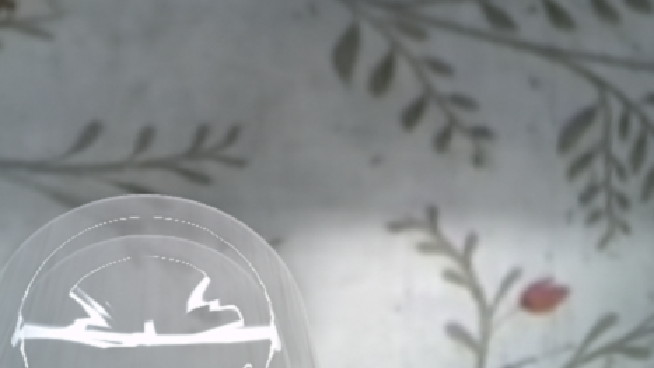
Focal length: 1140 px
Input: Let me check the distance from the point at [479, 241] to the point at [283, 181]. Give it in centimeters. Roughly is fine.
Output: 3 cm
Input: From this vantage point, how far off is the point at [485, 181] in centimeters? Roughly is fine.
Output: 15 cm
Input: Estimate depth: the point at [122, 69]. Give it in centimeters. Roughly is fine.
Output: 14 cm
Input: What depth does the camera see the point at [283, 181] at in centimeters? Roughly is fine.
Output: 15 cm
Input: Can you tell how far the point at [3, 93] is from the camera in centimeters? Roughly is fine.
Output: 14 cm
Input: What's the range from the camera to the point at [140, 80] in centimeters? Roughly is fine.
Output: 14 cm
